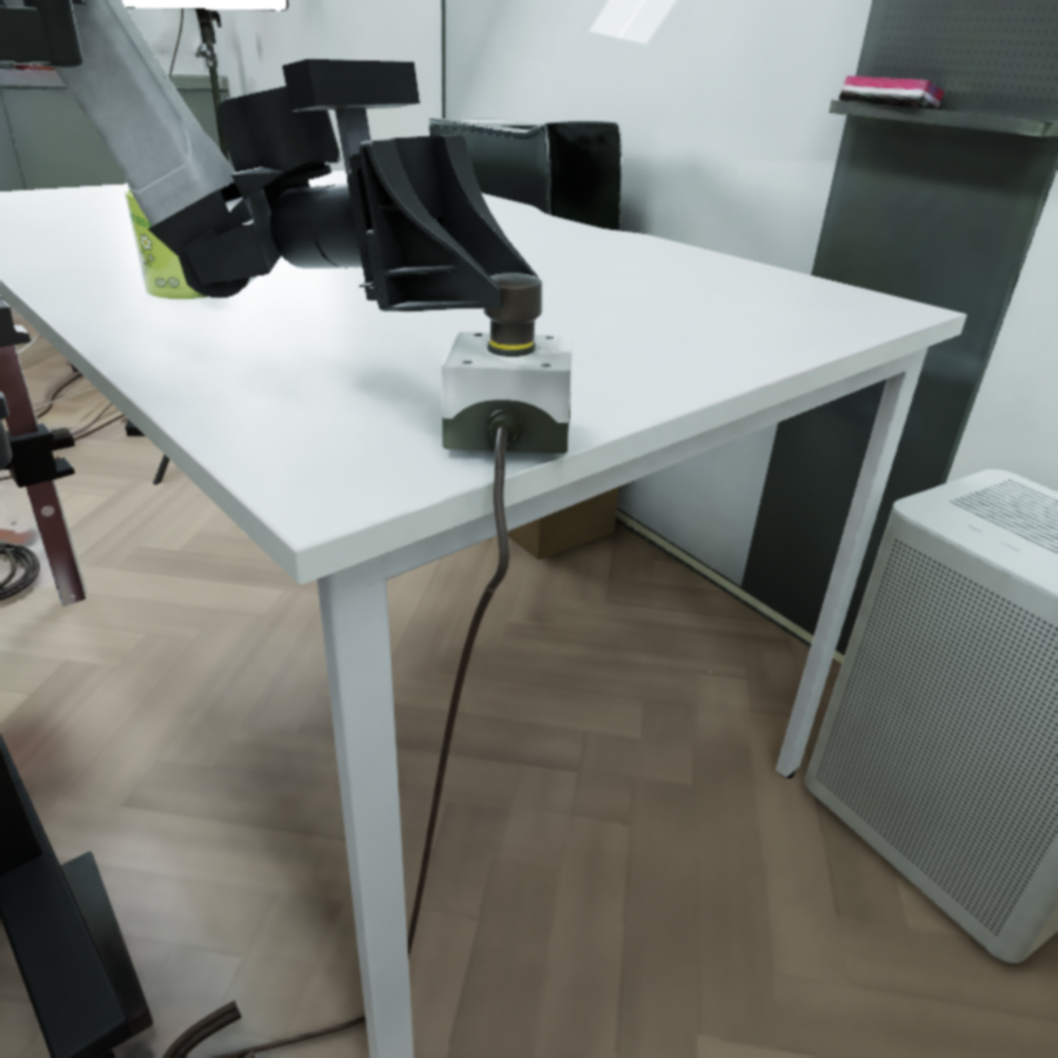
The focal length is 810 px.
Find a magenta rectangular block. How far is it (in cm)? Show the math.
Pixel: (904, 92)
Opposite edges: (843, 86), (942, 96)
Size in pixels = √((942 - 843)² + (96 - 86)²) = 100 px
Actual size ≈ 13.6 cm
Distance from the camera = focal length · actual size / size in pixels = 810 · 13.6 / 100 = 110.2 cm
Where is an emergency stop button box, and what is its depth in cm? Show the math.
Pixel: (491, 385)
Opposite edges: (504, 428), (509, 272)
Size in pixels = √((509 - 504)² + (428 - 272)²) = 156 px
Actual size ≈ 9.6 cm
Distance from the camera = focal length · actual size / size in pixels = 810 · 9.6 / 156 = 49.8 cm
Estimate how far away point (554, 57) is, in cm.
167.7
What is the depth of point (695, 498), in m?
1.69
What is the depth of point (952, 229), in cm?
113.3
